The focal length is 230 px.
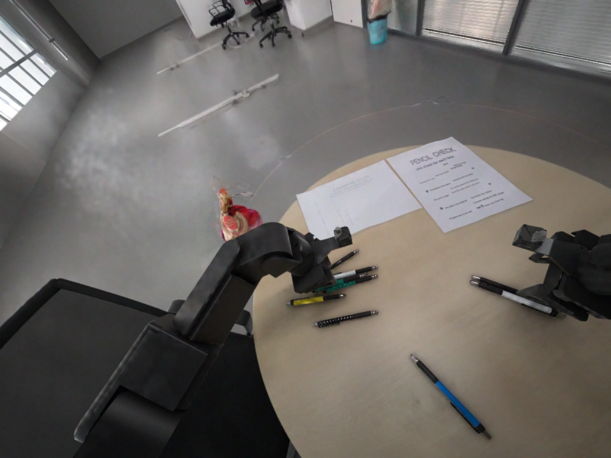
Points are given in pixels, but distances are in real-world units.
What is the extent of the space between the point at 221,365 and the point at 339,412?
0.531m

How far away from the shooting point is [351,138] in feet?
6.692

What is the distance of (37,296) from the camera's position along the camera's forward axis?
1.944 ft

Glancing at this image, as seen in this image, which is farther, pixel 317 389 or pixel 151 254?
pixel 151 254

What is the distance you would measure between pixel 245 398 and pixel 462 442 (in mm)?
598

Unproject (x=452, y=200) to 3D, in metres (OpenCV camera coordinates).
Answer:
(0.375, -0.074, 0.599)

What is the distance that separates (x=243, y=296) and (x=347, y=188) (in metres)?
0.478

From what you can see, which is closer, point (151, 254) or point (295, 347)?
point (295, 347)

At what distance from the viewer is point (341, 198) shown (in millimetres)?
707

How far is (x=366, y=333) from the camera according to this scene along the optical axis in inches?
19.10

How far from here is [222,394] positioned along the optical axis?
2.468 ft

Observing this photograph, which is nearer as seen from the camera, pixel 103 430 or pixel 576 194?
pixel 103 430

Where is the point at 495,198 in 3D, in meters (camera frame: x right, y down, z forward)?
(0.460, -0.073, 0.568)

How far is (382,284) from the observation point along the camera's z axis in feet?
1.743

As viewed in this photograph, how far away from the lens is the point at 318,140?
2157mm

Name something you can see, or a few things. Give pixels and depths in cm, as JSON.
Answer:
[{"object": "black writing instrument", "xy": [335, 321], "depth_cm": 50.5}, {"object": "blue writing instrument", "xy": [441, 387], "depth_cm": 39.6}, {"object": "white paper sheet", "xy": [360, 206], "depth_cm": 66.9}]

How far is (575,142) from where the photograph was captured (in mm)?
1417

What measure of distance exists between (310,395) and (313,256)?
0.274 metres
